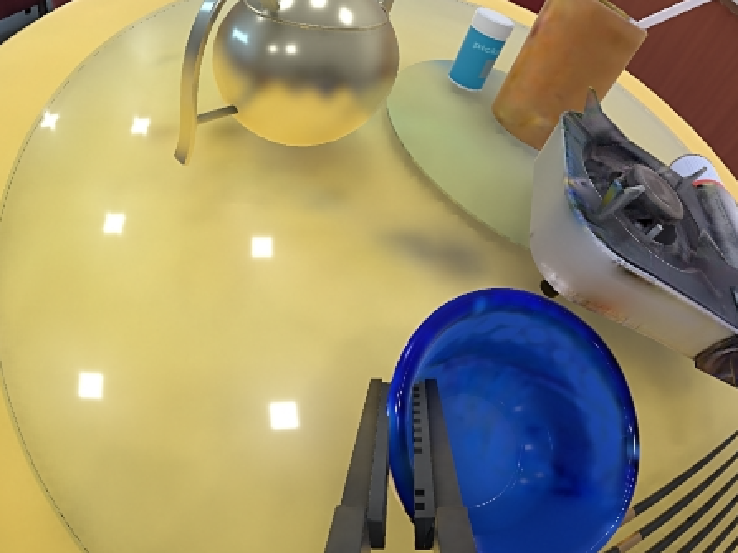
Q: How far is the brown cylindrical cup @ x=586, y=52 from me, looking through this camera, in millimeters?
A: 263 millimeters from the camera.
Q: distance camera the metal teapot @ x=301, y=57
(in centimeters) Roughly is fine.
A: That's 19 centimeters.
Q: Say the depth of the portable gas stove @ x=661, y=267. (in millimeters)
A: Maybe 186 millimeters.
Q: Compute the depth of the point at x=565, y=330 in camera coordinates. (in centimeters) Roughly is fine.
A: Estimated at 14 centimeters.
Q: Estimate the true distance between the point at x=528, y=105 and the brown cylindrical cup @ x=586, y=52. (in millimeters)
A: It's about 80 millimeters.
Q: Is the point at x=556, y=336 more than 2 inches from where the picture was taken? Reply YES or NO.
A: YES
